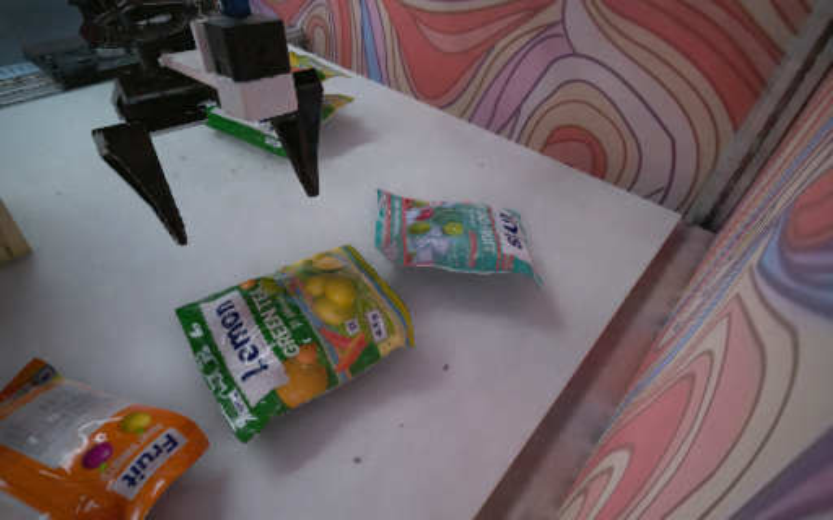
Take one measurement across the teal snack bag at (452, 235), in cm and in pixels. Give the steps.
Actual size ~ 14.8 cm
Opposite edges: (375, 222), (528, 248)
Size in the image = sqrt((528 - 375)**2 + (248 - 222)**2) = 155 px
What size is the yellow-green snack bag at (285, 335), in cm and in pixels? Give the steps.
Actual size ~ 14.7 cm
Opposite edges: (205, 379), (385, 281)
Size in the image = sqrt((385 - 205)**2 + (379 - 281)**2) = 205 px
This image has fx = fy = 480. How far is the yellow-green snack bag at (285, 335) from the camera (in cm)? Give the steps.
Distance = focal length * actual size / size in the image = 480 * 14.7 / 205 = 34.4 cm
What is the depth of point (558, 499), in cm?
31.5
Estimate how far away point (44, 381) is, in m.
0.312
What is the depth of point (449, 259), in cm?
40.0
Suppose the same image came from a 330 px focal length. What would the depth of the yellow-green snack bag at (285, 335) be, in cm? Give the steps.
Distance = focal length * actual size / size in the image = 330 * 14.7 / 205 = 23.7 cm
